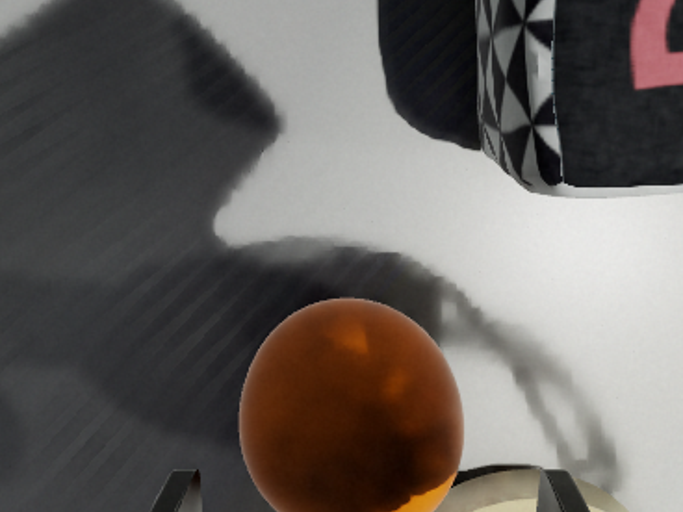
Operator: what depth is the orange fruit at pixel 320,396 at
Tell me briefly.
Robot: Approximately 17.2 cm.
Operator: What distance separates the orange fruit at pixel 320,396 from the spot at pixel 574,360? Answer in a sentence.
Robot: The distance is about 11.0 cm.
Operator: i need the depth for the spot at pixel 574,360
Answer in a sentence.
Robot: It's 23.5 cm away.
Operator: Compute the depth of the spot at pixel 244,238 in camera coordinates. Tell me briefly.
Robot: About 22.6 cm.
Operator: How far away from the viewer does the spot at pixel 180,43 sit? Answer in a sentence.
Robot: I'd estimate 21.1 cm.
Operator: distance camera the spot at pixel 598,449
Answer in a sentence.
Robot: It's about 24.3 cm away.
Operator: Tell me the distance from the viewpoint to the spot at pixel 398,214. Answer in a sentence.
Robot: The camera is 22.3 cm from the spot at pixel 398,214.
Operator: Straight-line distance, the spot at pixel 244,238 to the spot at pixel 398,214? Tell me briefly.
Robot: roughly 5.5 cm
